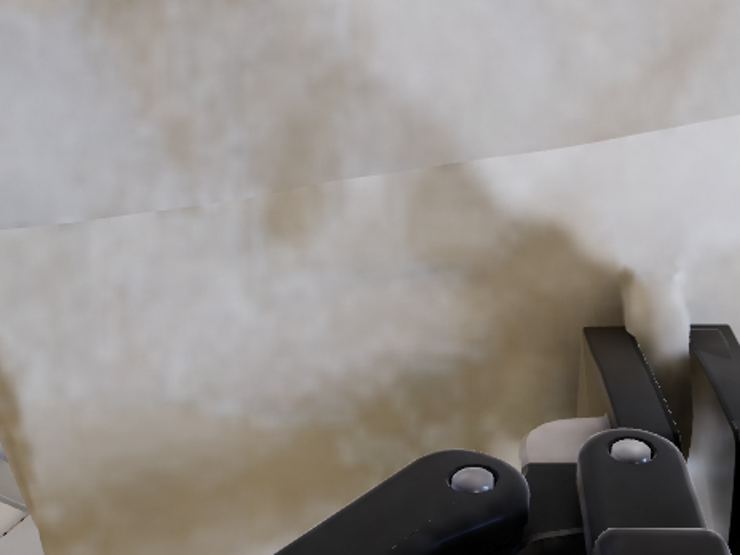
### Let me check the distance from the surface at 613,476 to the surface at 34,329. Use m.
0.099 m

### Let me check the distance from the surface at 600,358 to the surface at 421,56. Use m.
0.063 m

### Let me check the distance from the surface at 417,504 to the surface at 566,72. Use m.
0.092 m

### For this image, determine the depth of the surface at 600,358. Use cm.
15.3 cm

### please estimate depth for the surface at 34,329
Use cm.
17.5 cm

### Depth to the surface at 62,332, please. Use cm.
17.6 cm

